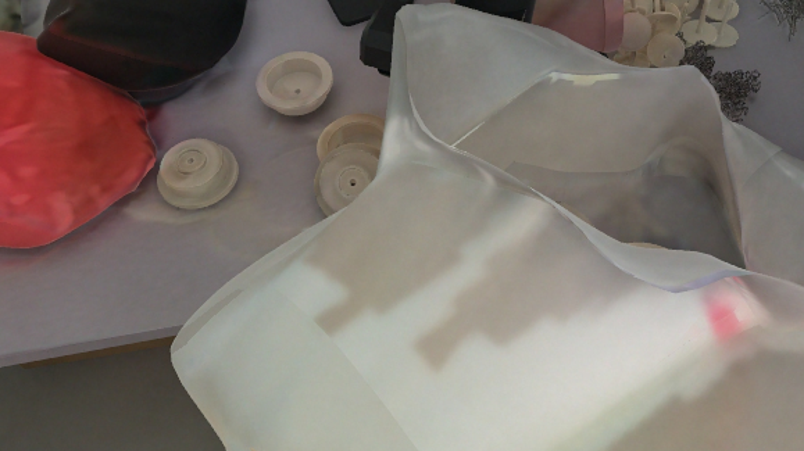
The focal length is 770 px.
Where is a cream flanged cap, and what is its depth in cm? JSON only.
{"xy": [293, 74], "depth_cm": 74.6}
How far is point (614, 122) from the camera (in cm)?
52.9
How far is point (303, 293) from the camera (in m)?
0.404
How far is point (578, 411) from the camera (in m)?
0.367
